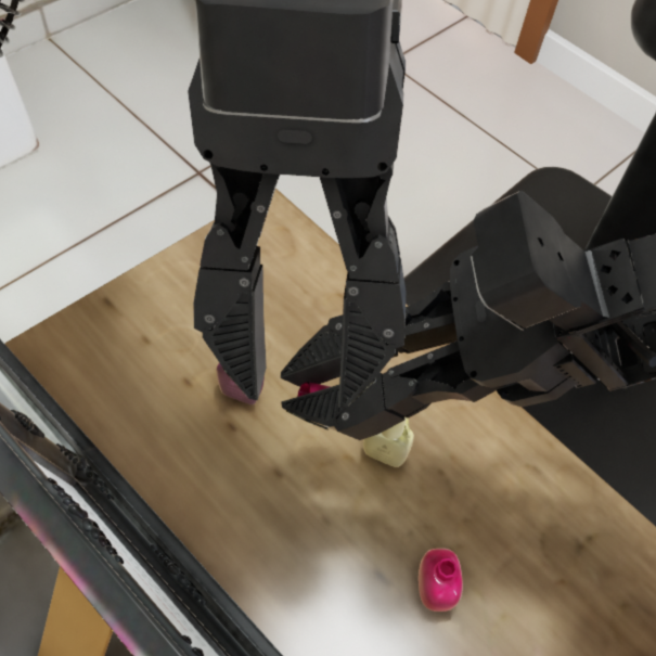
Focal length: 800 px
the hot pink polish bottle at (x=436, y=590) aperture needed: 3.2 centimetres
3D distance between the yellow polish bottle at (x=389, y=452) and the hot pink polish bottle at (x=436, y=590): 11.2 centimetres
